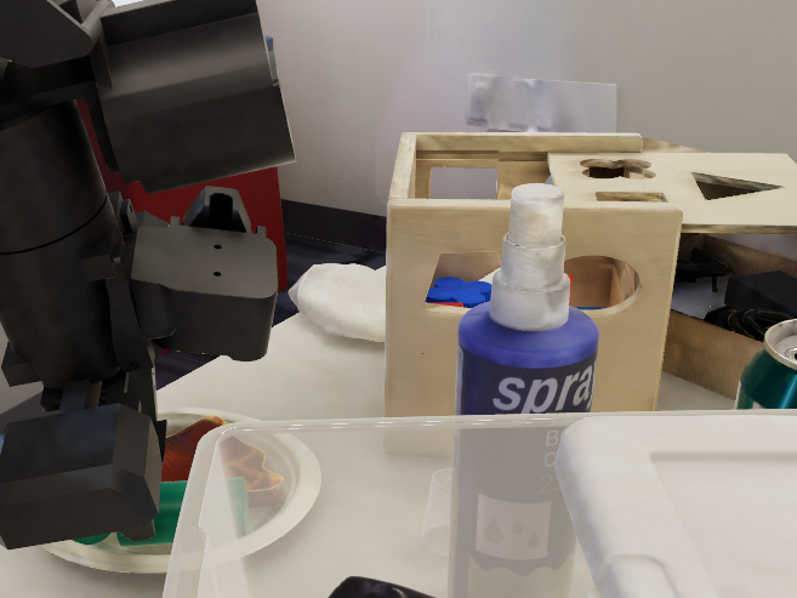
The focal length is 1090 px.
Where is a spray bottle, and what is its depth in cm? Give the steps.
Pixel: (501, 364)
Edges: (456, 358), (596, 364)
Size in pixels = √((596 - 456)² + (364 - 358)²) = 140 px
Real size ≈ 5.0 cm
Depth = focal length · real size / size in pixels = 1090 · 5.0 / 140 = 38.9 cm
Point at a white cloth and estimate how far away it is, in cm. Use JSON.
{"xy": [336, 296], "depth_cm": 74.6}
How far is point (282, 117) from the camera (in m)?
0.370
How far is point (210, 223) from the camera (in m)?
0.465
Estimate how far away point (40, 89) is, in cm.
37.5
